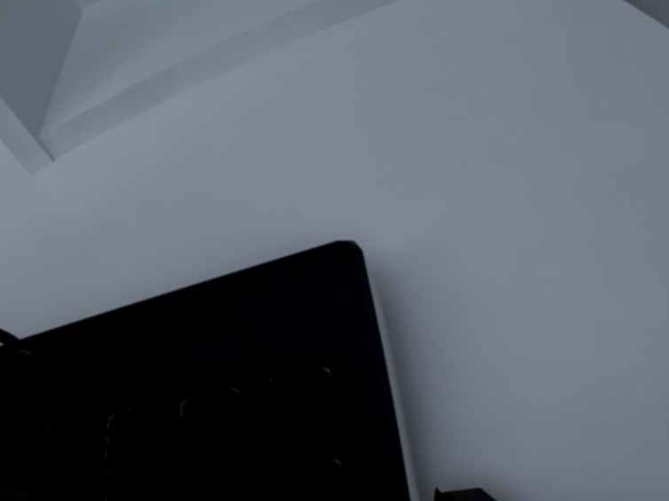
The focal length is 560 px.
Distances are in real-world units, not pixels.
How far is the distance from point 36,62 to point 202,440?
0.948 ft

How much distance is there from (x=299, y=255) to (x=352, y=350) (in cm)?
3.0

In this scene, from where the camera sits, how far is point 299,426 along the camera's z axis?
101 millimetres

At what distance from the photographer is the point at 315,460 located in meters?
0.105

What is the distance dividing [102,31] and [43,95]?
88 millimetres

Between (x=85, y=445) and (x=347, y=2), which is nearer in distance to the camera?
(x=85, y=445)

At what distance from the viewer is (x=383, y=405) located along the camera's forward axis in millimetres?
108

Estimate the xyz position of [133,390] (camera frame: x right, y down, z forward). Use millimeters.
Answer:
(-48, 34, 126)

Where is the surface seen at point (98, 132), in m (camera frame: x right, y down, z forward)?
(-0.122, -0.064, 0.273)

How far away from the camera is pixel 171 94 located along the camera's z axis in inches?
10.67

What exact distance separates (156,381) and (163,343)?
0.010 metres

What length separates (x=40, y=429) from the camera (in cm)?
12.7

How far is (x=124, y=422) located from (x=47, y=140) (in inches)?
8.31

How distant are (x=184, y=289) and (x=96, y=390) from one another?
35mm

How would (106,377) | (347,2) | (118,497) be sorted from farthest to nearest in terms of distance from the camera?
(347,2) → (106,377) → (118,497)

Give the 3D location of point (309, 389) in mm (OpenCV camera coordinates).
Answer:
(-4, 26, 105)

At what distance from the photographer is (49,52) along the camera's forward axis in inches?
12.61

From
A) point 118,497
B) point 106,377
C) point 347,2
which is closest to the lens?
point 118,497

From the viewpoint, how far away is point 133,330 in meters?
0.137

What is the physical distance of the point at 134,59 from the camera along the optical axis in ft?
0.939

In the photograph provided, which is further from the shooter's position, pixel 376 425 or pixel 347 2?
pixel 347 2

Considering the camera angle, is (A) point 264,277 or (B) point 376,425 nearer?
(B) point 376,425

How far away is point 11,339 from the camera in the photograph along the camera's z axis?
0.154 metres
